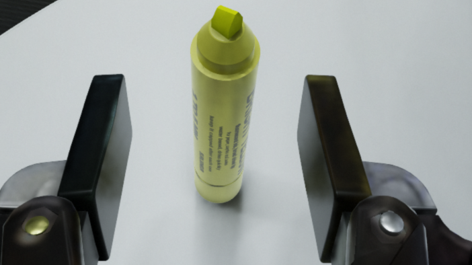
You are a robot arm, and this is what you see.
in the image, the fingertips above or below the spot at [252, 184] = Above.
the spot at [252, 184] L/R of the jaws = Right.
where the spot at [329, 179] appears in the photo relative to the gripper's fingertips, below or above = Below.
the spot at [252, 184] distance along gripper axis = 0.031 metres.
